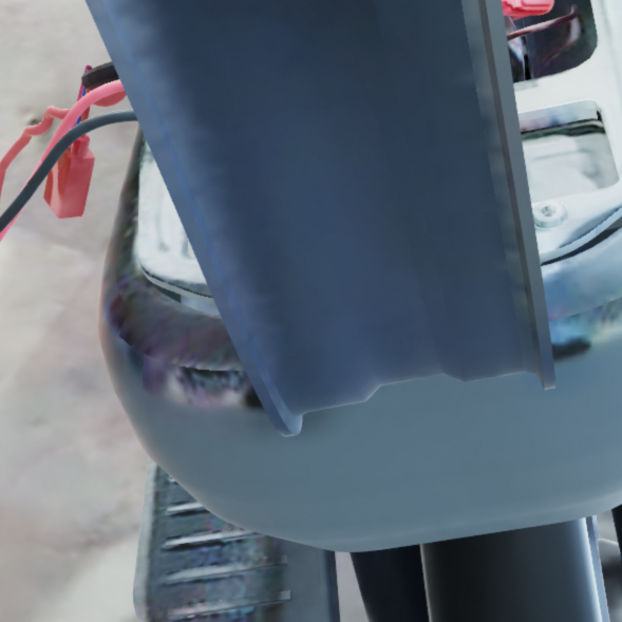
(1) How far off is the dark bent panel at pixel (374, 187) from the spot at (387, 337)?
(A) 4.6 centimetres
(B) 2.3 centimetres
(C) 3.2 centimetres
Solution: A
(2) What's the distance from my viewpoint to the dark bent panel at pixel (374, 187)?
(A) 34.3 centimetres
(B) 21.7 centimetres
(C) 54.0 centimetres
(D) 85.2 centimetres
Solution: A
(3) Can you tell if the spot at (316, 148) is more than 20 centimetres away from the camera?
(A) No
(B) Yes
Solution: B
